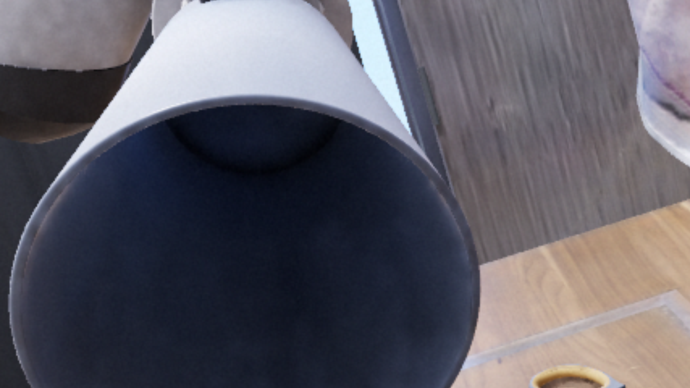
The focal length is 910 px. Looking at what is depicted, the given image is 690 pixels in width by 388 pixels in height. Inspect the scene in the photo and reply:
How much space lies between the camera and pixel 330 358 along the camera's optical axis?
23.5 centimetres

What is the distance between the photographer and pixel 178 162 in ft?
1.073

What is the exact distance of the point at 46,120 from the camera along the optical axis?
48.6 centimetres

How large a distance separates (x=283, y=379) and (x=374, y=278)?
0.037 metres

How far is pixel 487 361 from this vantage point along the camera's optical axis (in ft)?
2.598

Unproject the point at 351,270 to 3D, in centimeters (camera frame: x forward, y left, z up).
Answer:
(26.4, -0.2, -2.2)

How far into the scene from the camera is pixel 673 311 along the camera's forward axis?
2.501 ft

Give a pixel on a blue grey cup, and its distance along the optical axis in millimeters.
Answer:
(283, 236), 301 millimeters

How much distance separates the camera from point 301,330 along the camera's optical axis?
9.87 inches

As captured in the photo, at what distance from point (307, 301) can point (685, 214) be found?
790 mm

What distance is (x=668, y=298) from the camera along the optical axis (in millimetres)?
787

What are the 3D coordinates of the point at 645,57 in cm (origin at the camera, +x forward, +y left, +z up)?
(114.6, -39.1, 17.9)

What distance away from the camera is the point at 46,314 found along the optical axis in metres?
0.194
